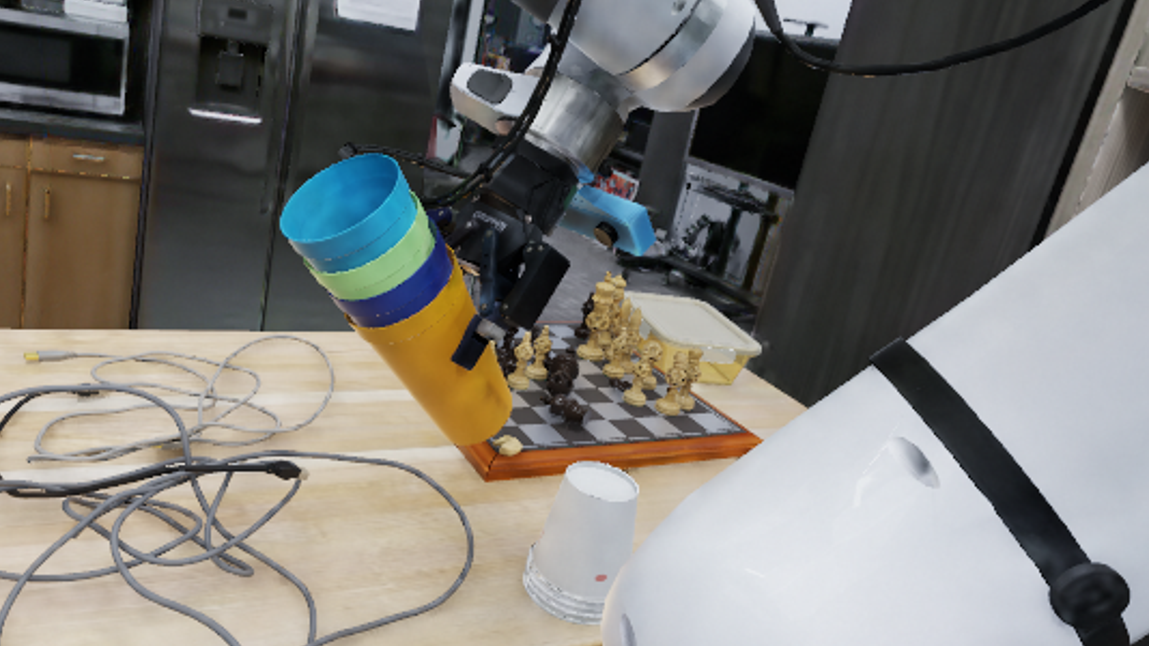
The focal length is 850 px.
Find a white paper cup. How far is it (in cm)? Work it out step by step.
Location: (573, 569)
Edge pixels: (561, 594), (618, 469)
Size in the image = √((618 - 561)² + (594 - 469)²) = 137 px
Physical size ≈ 10.7 cm
Distance from the camera = focal length · physical size / size in the image = 850 · 10.7 / 137 = 66.4 cm
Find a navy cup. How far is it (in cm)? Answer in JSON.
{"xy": [431, 287], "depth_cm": 56.9}
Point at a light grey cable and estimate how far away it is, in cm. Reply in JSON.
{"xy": [52, 356], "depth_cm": 90.4}
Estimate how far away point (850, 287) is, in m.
1.411
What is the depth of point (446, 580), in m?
0.678
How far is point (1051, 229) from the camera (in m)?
1.175
